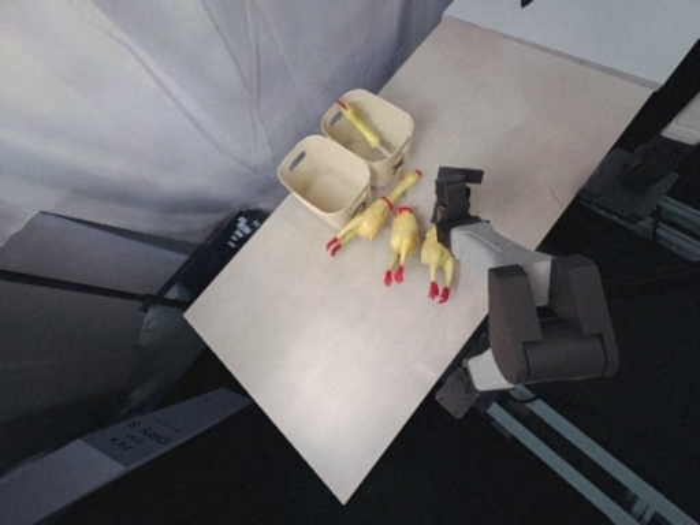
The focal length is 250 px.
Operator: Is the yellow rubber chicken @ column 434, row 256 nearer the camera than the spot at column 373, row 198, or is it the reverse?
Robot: yellow rubber chicken @ column 434, row 256
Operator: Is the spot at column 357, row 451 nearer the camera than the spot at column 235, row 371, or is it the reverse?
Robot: spot at column 357, row 451
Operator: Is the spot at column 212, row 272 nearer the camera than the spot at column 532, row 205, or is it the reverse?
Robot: spot at column 532, row 205
